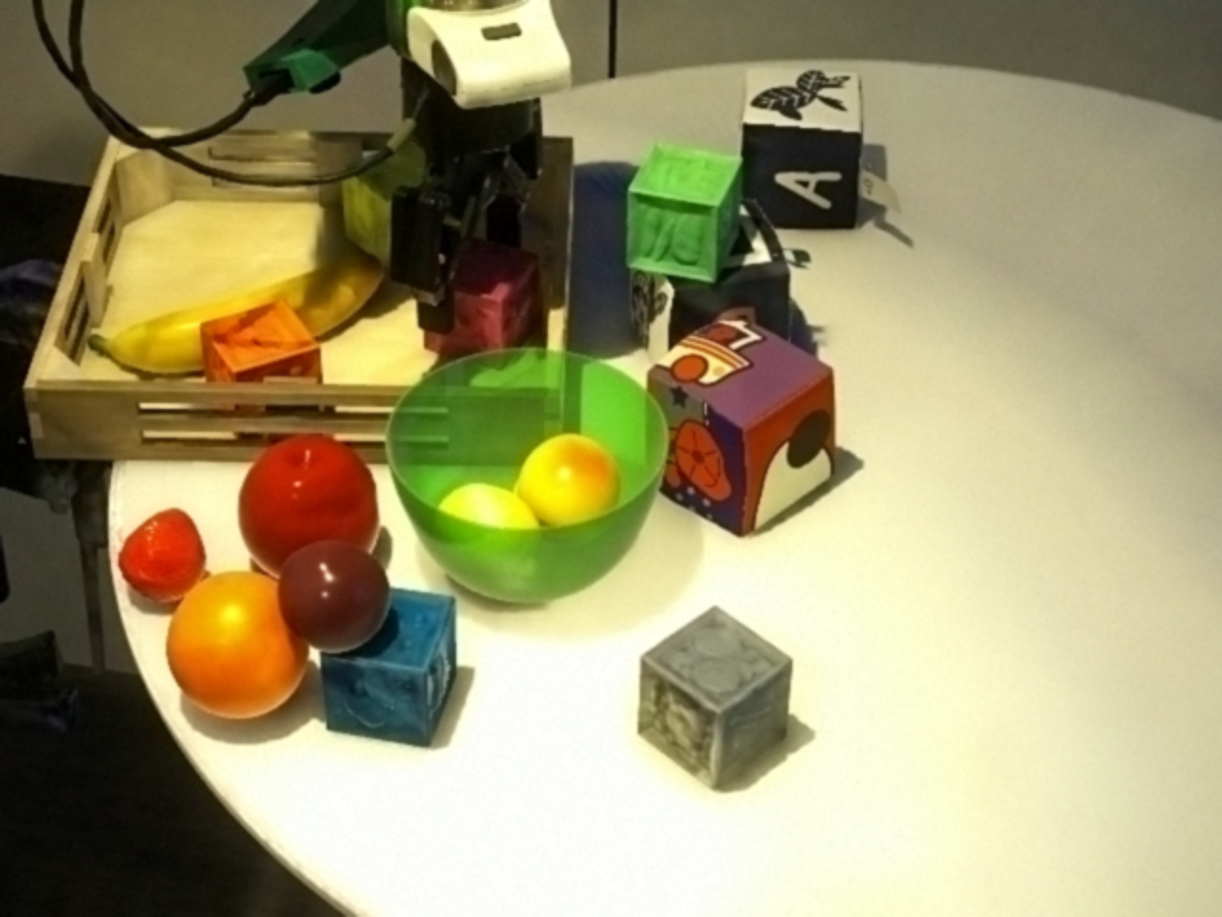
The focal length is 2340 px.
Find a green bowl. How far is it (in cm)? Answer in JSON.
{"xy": [470, 407], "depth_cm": 129.0}
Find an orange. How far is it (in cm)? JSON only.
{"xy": [235, 623], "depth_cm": 113.4}
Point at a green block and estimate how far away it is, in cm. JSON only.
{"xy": [665, 190], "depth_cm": 132.9}
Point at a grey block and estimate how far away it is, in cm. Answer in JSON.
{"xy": [722, 673], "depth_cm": 113.2}
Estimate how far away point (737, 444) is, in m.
1.25
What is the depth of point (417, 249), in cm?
130.6
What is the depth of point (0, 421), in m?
1.44
